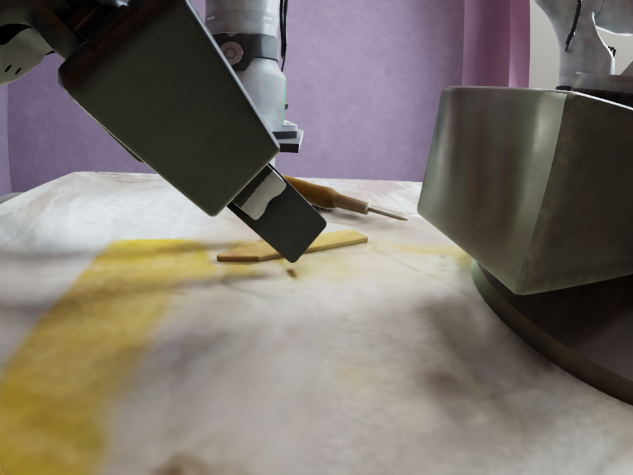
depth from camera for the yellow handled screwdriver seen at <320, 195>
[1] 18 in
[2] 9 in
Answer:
[2] 9 in
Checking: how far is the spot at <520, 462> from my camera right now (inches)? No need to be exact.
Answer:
2 in.
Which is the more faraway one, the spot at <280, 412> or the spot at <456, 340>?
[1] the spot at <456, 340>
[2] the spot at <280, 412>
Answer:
[1] the spot at <456, 340>
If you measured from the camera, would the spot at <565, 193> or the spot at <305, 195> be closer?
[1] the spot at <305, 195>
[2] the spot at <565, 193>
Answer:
[2] the spot at <565, 193>
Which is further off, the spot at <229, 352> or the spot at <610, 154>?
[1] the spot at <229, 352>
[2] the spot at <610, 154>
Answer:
[1] the spot at <229, 352>
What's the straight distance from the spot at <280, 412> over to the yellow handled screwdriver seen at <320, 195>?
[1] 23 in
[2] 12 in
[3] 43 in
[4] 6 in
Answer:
[4] 6 in
